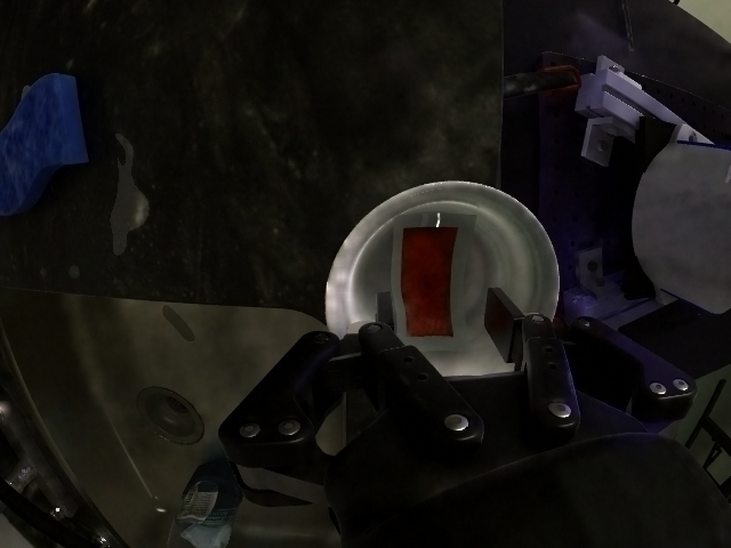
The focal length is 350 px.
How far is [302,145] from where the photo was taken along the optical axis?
0.594 ft

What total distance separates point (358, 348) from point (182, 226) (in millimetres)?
145

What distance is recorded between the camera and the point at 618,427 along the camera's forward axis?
0.212 feet

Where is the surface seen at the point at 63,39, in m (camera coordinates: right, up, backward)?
(-0.223, 0.173, -0.143)

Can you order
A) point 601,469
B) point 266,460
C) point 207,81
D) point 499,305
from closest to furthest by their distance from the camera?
point 601,469, point 266,460, point 499,305, point 207,81

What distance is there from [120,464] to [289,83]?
62.3 cm

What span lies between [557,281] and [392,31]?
16.1 cm

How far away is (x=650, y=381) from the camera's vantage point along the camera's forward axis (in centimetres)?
7.4

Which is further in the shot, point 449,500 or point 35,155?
point 35,155

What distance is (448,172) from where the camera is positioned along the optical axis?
188mm

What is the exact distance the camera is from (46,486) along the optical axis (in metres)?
0.276

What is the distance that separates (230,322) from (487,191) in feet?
1.066

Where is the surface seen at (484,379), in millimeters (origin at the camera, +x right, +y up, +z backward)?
(34, -30, -93)

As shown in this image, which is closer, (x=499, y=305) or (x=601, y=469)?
(x=601, y=469)

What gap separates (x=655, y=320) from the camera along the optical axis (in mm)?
344

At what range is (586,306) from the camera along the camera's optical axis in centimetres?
28.5

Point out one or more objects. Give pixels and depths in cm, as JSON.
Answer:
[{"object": "packet", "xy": [425, 315], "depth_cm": 20.4}]

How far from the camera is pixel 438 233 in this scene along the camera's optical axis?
18.6 centimetres
